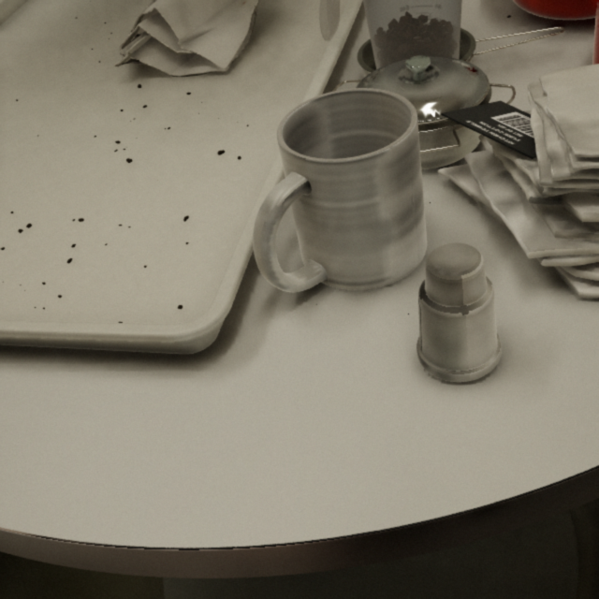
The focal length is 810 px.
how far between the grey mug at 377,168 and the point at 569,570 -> Somewhere around 83.3 centimeters.
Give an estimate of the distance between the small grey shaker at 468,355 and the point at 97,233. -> Estimated: 29.7 centimeters.
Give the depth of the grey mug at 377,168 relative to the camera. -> Estimated at 44.2 centimeters.
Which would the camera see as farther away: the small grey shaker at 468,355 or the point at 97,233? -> The point at 97,233 is more distant.
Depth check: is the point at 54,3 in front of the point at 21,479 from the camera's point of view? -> No.
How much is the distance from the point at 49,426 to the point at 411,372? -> It comes to 20.6 centimeters.
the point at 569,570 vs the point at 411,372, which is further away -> Farther: the point at 569,570
